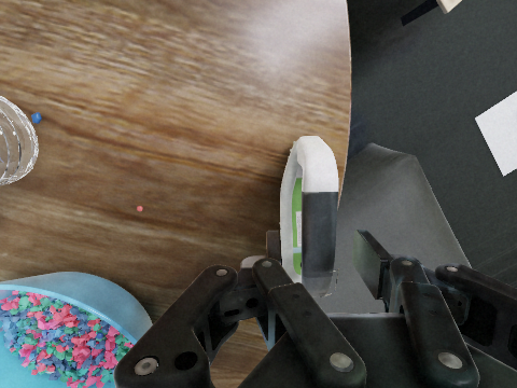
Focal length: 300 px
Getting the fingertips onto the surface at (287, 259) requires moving one centimetre to the left, three centimetres down and three centimetres forward.
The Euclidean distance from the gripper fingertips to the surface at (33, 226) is twenty-two centimetres.
